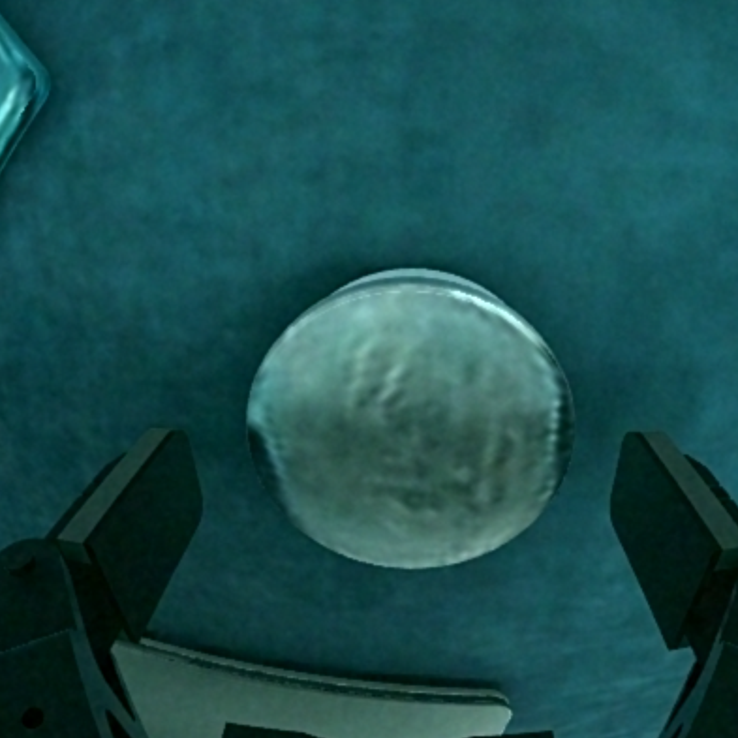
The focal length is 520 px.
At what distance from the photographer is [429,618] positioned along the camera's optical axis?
16.4cm

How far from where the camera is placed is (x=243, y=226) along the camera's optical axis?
11.8 cm

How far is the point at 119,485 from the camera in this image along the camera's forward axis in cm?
7.8

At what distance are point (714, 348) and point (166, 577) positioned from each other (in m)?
0.14

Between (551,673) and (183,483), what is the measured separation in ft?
0.54

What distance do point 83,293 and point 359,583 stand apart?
12.0cm

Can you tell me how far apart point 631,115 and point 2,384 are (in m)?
0.20

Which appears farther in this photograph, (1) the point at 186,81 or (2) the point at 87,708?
(1) the point at 186,81

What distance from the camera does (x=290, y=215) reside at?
0.12 m

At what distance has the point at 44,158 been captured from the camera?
114mm

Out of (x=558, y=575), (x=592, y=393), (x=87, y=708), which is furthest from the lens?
(x=558, y=575)

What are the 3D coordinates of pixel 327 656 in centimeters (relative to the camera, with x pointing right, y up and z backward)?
(-1.8, -10.9, -17.8)

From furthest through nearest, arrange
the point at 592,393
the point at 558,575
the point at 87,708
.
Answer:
the point at 558,575 > the point at 592,393 > the point at 87,708

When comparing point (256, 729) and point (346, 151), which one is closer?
point (256, 729)

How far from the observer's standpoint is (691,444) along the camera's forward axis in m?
0.13

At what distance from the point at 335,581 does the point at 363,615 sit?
0.02 m

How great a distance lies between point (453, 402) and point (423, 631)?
4.33 inches

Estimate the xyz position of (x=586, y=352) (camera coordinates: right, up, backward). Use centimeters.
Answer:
(5.4, 0.4, -12.2)

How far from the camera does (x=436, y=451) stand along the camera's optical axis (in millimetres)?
103

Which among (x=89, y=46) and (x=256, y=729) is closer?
(x=256, y=729)

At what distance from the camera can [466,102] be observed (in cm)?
10.2

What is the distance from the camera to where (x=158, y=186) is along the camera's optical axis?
11.5 centimetres

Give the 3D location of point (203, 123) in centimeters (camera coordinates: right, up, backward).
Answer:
(-3.9, 5.7, -10.9)
